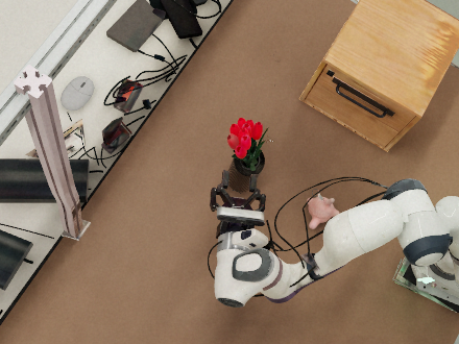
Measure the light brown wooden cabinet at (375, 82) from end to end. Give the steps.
Actual size ≈ 47.3 cm
Endpoints: (348, 128), (424, 0)
Size in pixels = √((424 − 348)² + (128 − 0)²) = 149 px
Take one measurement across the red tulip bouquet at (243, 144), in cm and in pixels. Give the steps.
Actual size ≈ 11.7 cm
Endpoints: (239, 159), (252, 119)
Size in pixels = √((252 − 239)² + (159 − 119)²) = 42 px
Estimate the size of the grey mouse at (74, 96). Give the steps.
Actual size ≈ 12.3 cm
Endpoints: (65, 108), (89, 78)
Size in pixels = √((89 − 65)² + (108 − 78)²) = 38 px
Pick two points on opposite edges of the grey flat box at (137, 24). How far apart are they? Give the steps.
Actual size ≈ 11.4 cm
Endpoints: (123, 13), (150, 35)
Size in pixels = √((150 − 123)² + (35 − 13)²) = 35 px
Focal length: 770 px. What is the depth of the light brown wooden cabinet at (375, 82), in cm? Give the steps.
Depth = focal length × actual size / size in pixels = 770 × 47.3 / 149 = 244.4 cm
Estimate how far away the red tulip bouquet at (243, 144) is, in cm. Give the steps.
Depth = focal length × actual size / size in pixels = 770 × 11.7 / 42 = 214.5 cm
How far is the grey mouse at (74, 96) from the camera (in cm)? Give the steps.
Depth = focal length × actual size / size in pixels = 770 × 12.3 / 38 = 249.2 cm
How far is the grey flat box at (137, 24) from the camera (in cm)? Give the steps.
Depth = focal length × actual size / size in pixels = 770 × 11.4 / 35 = 250.8 cm
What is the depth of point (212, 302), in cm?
229.6
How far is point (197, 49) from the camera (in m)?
2.551
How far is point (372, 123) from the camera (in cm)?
243.1
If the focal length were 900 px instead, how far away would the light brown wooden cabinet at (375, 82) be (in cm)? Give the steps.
Depth = focal length × actual size / size in pixels = 900 × 47.3 / 149 = 285.7 cm
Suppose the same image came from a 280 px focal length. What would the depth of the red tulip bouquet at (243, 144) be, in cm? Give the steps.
Depth = focal length × actual size / size in pixels = 280 × 11.7 / 42 = 78.0 cm
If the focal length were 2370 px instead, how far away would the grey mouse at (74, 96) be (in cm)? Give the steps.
Depth = focal length × actual size / size in pixels = 2370 × 12.3 / 38 = 767.1 cm
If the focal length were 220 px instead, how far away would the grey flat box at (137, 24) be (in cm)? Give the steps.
Depth = focal length × actual size / size in pixels = 220 × 11.4 / 35 = 71.7 cm
